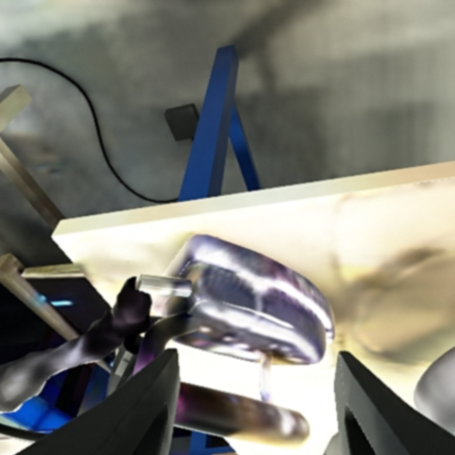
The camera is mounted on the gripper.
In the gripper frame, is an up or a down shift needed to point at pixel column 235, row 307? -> It's down.
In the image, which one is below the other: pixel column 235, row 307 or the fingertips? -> In the image, the fingertips are below pixel column 235, row 307.
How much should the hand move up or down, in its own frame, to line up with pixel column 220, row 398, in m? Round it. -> It's 0.14 m down.
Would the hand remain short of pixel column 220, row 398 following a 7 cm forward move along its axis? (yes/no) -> Yes.
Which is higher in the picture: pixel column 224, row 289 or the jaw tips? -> Pixel column 224, row 289 is higher in the picture.
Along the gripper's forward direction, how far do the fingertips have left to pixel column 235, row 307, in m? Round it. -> Around 0.17 m forward.
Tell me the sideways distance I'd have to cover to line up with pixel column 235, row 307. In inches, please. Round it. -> 1 in left, approximately.
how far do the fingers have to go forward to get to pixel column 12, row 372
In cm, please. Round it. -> Close to 14 cm.
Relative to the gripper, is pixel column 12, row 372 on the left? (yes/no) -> Yes.
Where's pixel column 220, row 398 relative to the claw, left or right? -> Left, as far as I can tell.
